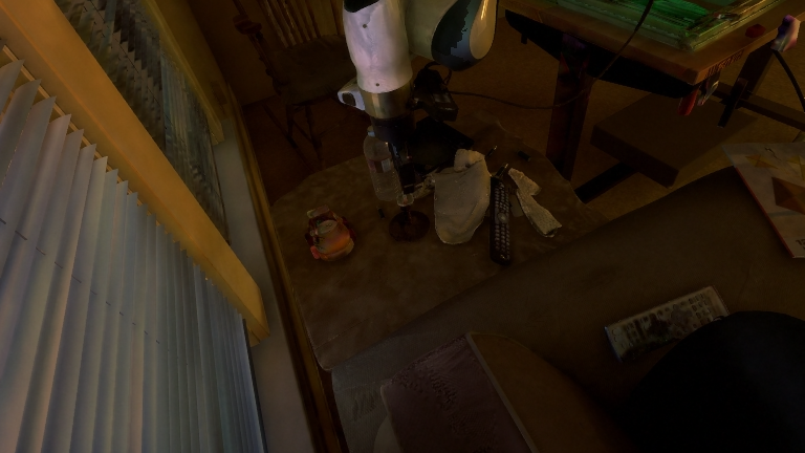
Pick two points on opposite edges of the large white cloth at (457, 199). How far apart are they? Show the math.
Physical size ~ 15.6 cm
Opposite edges: (435, 219), (489, 172)
Size in pixels = sqrt((489 - 435)**2 + (219 - 172)**2) = 72 px
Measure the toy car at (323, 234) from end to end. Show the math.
Physical size ~ 10.0 cm
Opposite edges: (307, 242), (348, 223)
Size in pixels = sqrt((348 - 307)**2 + (242 - 223)**2) = 45 px
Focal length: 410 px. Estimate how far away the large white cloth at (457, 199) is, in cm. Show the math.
Depth = focal length * physical size / size in pixels = 410 * 15.6 / 72 = 88.8 cm
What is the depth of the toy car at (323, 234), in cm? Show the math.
Depth = focal length * physical size / size in pixels = 410 * 10.0 / 45 = 91.1 cm
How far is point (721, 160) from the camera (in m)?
1.685
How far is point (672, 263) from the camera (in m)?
0.612
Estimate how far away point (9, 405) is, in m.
0.237
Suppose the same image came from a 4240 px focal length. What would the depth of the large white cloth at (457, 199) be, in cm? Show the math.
Depth = focal length * physical size / size in pixels = 4240 * 15.6 / 72 = 918.7 cm
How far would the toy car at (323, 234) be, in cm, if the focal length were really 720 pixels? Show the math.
Depth = focal length * physical size / size in pixels = 720 * 10.0 / 45 = 160.0 cm
